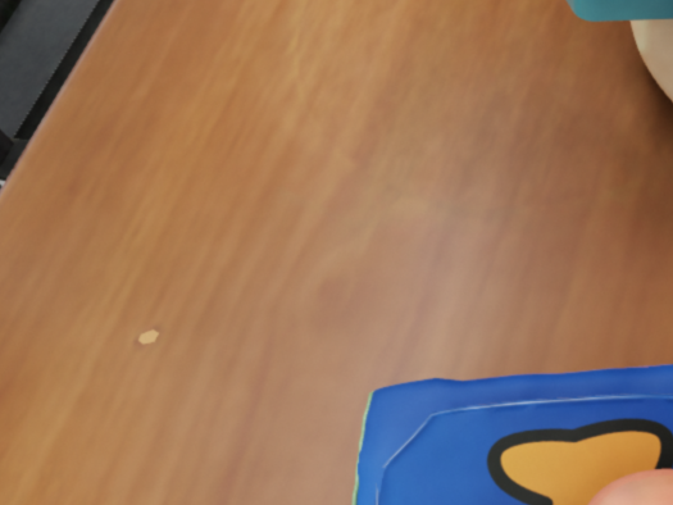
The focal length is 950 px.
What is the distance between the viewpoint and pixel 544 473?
12.2 centimetres

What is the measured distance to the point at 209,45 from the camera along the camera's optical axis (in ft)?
0.975

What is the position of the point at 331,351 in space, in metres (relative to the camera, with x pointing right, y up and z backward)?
(-0.001, -0.024, -0.234)

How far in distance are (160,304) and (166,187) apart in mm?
38

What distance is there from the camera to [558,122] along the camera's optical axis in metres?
0.248

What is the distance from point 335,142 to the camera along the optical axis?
0.869 feet

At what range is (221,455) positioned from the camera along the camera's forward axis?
8.98 inches

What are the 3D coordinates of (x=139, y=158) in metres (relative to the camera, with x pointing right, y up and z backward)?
(-0.058, 0.028, -0.282)

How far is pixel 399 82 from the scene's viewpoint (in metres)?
0.269

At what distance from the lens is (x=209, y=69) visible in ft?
0.958

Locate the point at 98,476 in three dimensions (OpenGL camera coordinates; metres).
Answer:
(-0.058, -0.055, -0.234)

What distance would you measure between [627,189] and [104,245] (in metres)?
0.142

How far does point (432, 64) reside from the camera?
0.269 m

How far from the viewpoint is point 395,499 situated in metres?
0.130
